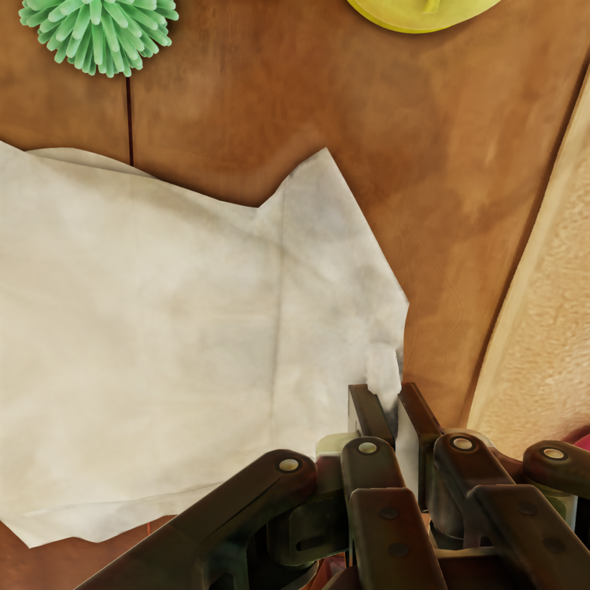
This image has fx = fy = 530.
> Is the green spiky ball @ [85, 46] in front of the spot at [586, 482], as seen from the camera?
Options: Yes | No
No
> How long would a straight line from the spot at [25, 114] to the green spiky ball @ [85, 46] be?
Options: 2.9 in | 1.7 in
1.7 in
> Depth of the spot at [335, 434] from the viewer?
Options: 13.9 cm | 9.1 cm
13.9 cm
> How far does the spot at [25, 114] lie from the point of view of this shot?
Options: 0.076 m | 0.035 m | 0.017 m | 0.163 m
0.163 m
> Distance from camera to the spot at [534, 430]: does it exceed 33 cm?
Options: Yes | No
No
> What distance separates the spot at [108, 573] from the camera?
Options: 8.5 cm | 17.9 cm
8.5 cm
